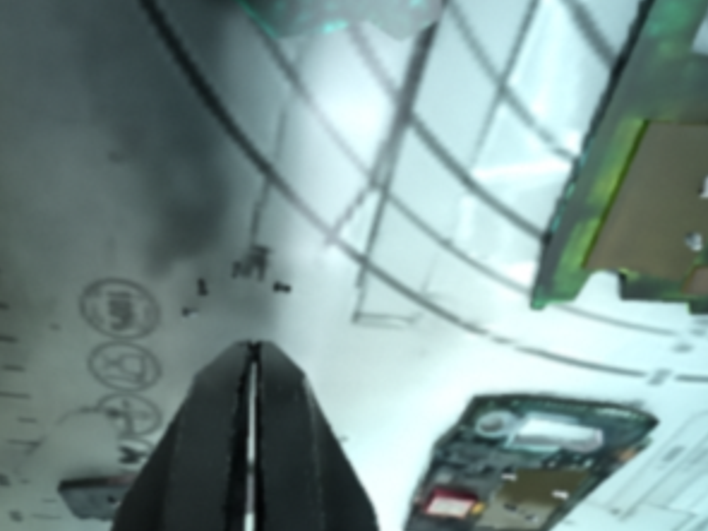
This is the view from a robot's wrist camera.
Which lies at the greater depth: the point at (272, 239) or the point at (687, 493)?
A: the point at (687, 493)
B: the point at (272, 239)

A: the point at (687, 493)

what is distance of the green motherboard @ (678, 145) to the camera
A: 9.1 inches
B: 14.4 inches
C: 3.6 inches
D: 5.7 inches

C: 3.6 inches

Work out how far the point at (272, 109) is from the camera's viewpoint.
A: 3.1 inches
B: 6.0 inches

A: 3.1 inches

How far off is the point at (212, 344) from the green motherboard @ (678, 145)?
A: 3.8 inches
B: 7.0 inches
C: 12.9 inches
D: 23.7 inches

A: 3.8 inches

